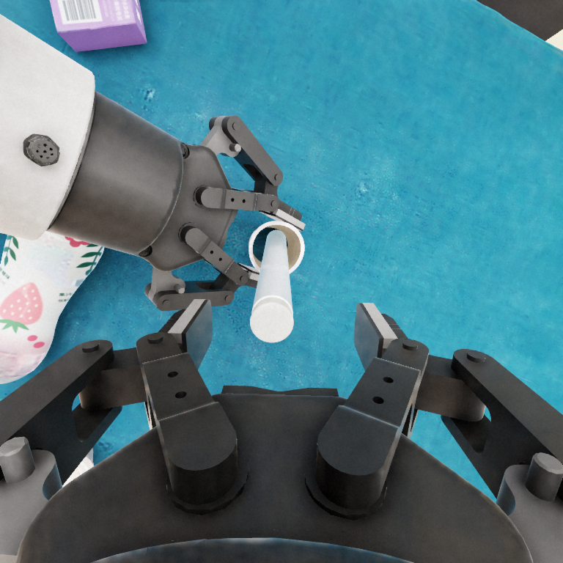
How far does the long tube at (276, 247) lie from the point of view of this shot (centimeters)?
25.8 cm
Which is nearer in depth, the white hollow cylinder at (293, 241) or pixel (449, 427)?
pixel (449, 427)
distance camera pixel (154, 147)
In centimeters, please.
16.0 cm
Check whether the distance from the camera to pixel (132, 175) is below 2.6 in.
no
